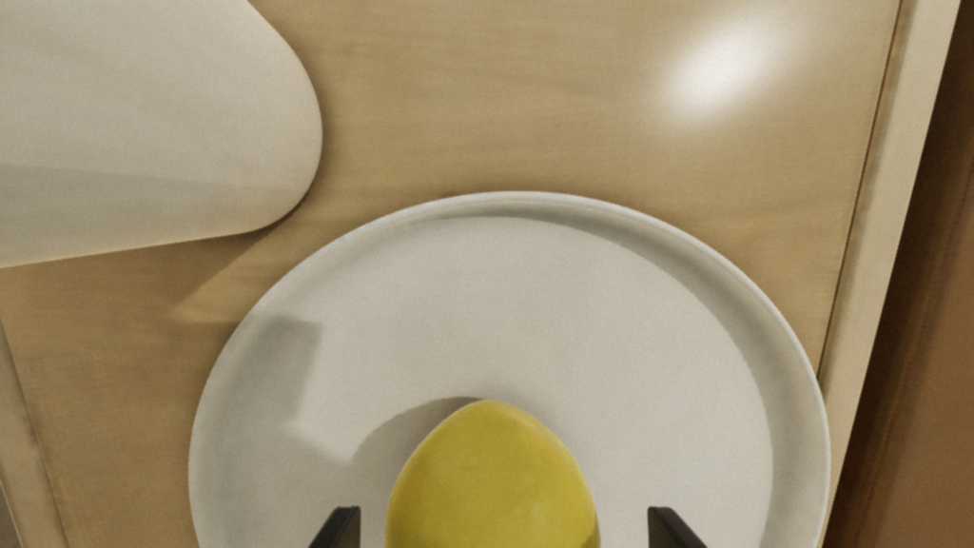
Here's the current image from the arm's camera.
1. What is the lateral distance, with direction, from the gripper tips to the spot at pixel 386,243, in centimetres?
left 4.5 cm
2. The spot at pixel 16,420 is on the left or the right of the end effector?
left
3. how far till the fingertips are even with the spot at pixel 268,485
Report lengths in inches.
around 1.5 in
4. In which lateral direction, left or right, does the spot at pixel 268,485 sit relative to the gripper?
left
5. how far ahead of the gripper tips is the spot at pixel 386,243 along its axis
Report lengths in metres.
around 0.008 m
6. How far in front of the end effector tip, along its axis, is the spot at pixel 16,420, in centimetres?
around 3.3 cm
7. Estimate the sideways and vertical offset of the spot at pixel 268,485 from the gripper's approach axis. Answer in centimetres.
left 10.6 cm, down 1.6 cm
